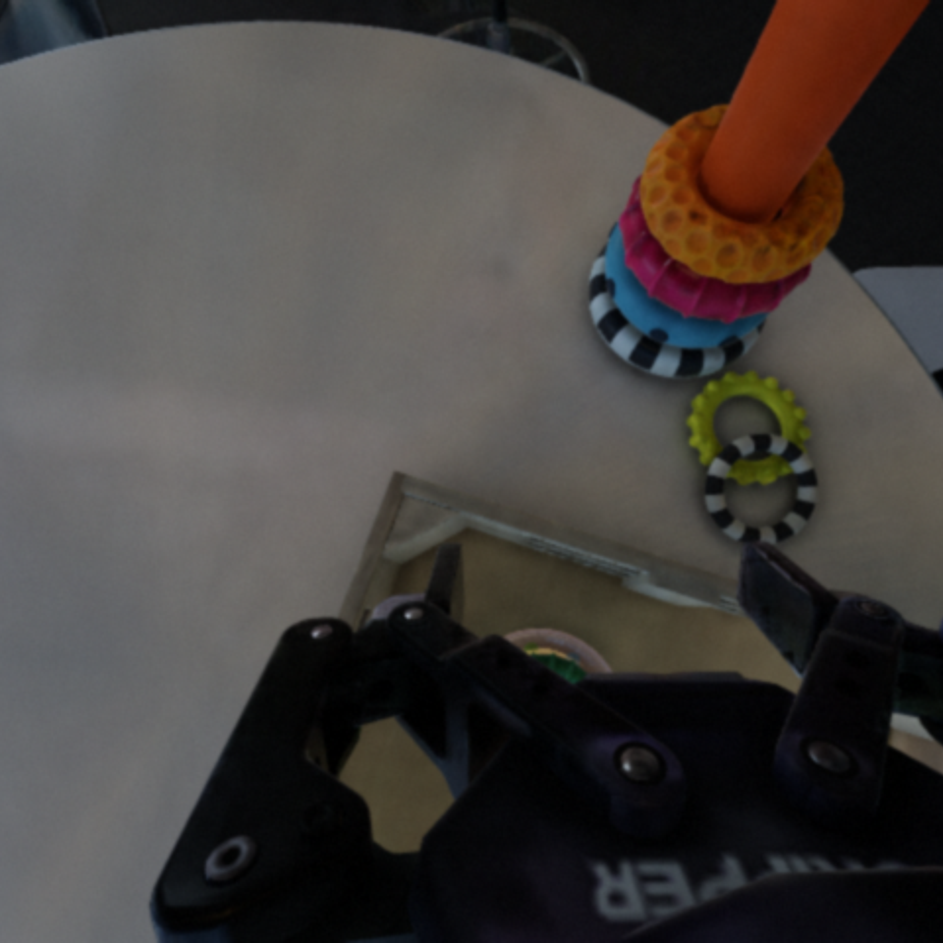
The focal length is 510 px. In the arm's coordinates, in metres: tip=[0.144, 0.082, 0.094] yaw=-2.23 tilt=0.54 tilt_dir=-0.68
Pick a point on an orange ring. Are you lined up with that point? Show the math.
Orange ring: at (684, 142)
Going straight down, the gripper lands at: (558, 569)
Offset right in the image ≈ 0.050 m
Offset up in the image ≈ 0.177 m
Image right, in the arm's axes = (cos(yaw), sin(yaw)) = (cos(-2.23), sin(-2.23)) = (-0.612, -0.790)
Image up, in the arm's axes = (-sin(yaw), cos(yaw)) = (0.790, -0.612)
Move = offset right * image right + offset up * image up = 0.050 * (-0.612, -0.790) + 0.177 * (0.790, -0.612) = (0.109, -0.148) m
New position = tip + move = (0.144, 0.082) + (0.109, -0.148) = (0.253, -0.066) m
Distance to move = sqrt(0.109^2 + (-0.148)^2) = 0.184 m
Lined up (within 0.02 m)? 0.184 >= 0.02, so no
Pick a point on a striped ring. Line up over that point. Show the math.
Striped ring: at (804, 474)
Going straight down, the gripper lands at: (558, 569)
Offset right in the image ≈ 0.132 m
Offset up in the image ≈ 0.048 m
Image right, in the arm's axes = (cos(yaw), sin(yaw)) = (cos(-2.23), sin(-2.23)) = (-0.612, -0.790)
Image up, in the arm's axes = (-sin(yaw), cos(yaw)) = (0.790, -0.612)
Move = offset right * image right + offset up * image up = 0.132 * (-0.612, -0.790) + 0.048 * (0.790, -0.612) = (-0.043, -0.134) m
New position = tip + move = (0.144, 0.082) + (-0.043, -0.134) = (0.101, -0.052) m
Distance to move = sqrt((-0.043)^2 + (-0.134)^2) = 0.141 m
Lined up already (within 0.02 m)? 0.141 >= 0.02, so no
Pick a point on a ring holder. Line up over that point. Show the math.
Ring holder: at (794, 101)
Going straight down, the gripper lands at: (558, 569)
Offset right in the image ≈ 0.068 m
Offset up in the image ≈ 0.144 m
Image right, in the arm's axes = (cos(yaw), sin(yaw)) = (cos(-2.23), sin(-2.23)) = (-0.612, -0.790)
Image up, in the arm's axes = (-sin(yaw), cos(yaw)) = (0.790, -0.612)
Move = offset right * image right + offset up * image up = 0.068 * (-0.612, -0.790) + 0.144 * (0.790, -0.612) = (0.072, -0.142) m
New position = tip + move = (0.144, 0.082) + (0.072, -0.142) = (0.216, -0.060) m
Distance to move = sqrt(0.072^2 + (-0.142)^2) = 0.159 m
Lined up already (within 0.02 m)? 0.159 >= 0.02, so no
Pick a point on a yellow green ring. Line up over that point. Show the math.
Yellow green ring: at (731, 384)
Going straight down, the gripper lands at: (558, 569)
Offset right in the image ≈ 0.103 m
Offset up in the image ≈ 0.104 m
Image right, in the arm's axes = (cos(yaw), sin(yaw)) = (cos(-2.23), sin(-2.23)) = (-0.612, -0.790)
Image up, in the arm's axes = (-sin(yaw), cos(yaw)) = (0.790, -0.612)
Move = offset right * image right + offset up * image up = 0.103 * (-0.612, -0.790) + 0.104 * (0.790, -0.612) = (0.019, -0.145) m
New position = tip + move = (0.144, 0.082) + (0.019, -0.145) = (0.163, -0.063) m
Distance to move = sqrt(0.019^2 + (-0.145)^2) = 0.146 m
Lined up already (within 0.02 m)? 0.146 >= 0.02, so no
